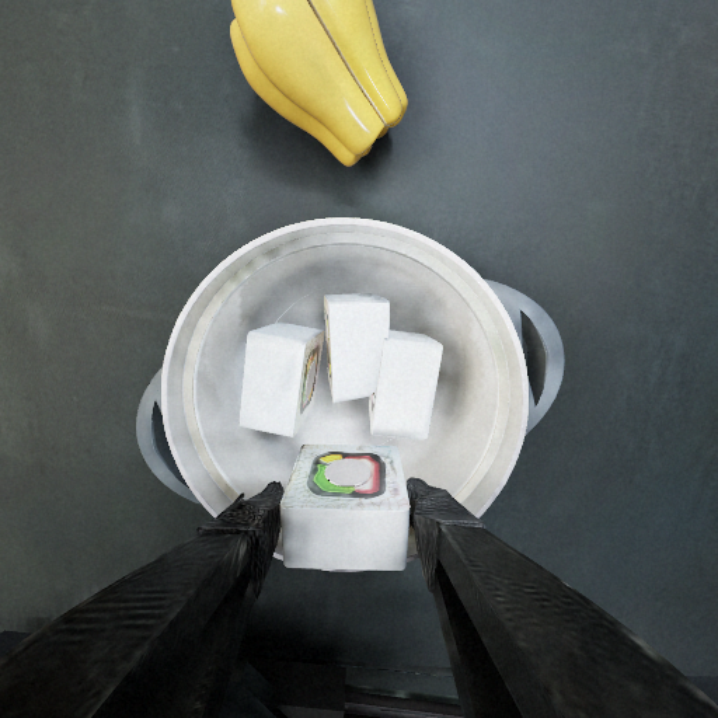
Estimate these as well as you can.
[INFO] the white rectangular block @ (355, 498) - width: 3.8cm
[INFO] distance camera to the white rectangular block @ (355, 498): 9.7cm
